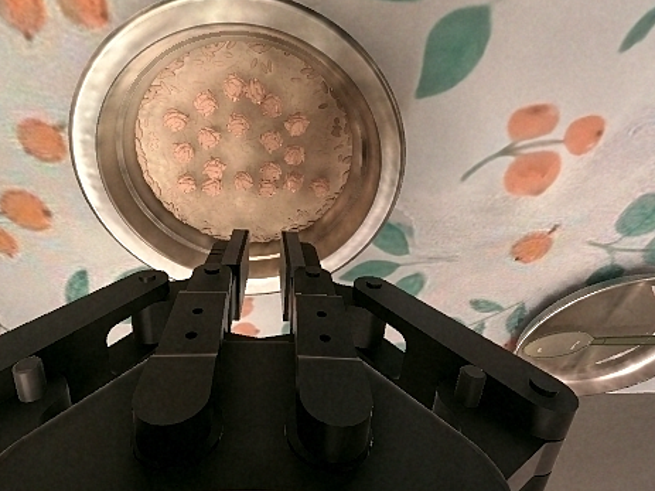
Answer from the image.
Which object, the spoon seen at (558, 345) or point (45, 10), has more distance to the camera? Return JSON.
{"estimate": "spoon seen at (558, 345)"}

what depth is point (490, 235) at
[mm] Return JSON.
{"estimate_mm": 234}

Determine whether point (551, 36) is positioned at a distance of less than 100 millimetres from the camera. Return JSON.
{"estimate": false}

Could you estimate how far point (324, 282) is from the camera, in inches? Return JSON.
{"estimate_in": 4.4}

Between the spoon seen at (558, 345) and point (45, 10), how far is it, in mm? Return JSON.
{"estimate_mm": 377}

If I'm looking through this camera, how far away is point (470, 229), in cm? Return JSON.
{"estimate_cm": 22.9}

